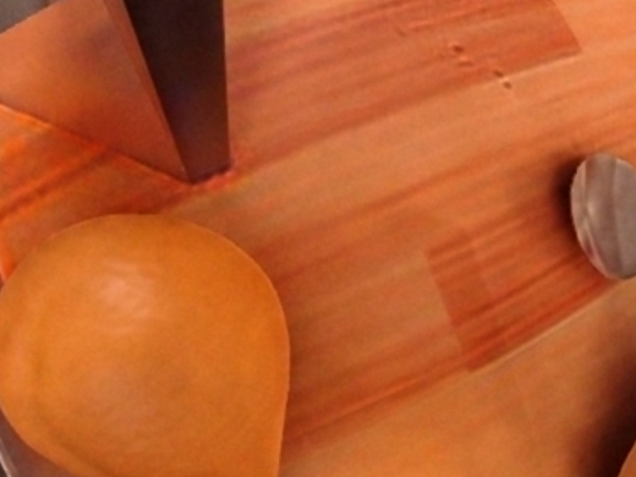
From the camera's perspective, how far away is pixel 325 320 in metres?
0.10

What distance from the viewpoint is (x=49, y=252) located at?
2.27 inches

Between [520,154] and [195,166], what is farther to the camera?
[520,154]

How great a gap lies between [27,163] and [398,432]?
105mm

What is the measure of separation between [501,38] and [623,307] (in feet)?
0.26

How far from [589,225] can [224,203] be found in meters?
0.09

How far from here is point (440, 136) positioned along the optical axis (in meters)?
0.11

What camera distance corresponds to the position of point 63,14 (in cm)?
9.7

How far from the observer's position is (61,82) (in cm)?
9.5

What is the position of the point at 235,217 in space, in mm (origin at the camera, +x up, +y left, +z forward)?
(5, 17, 97)

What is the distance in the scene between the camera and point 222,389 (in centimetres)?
5.9

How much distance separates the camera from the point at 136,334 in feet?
0.18

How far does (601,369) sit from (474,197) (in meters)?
0.06

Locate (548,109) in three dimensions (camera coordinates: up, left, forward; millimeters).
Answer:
(35, -62, 111)

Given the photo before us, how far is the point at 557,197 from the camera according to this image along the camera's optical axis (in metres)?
0.11
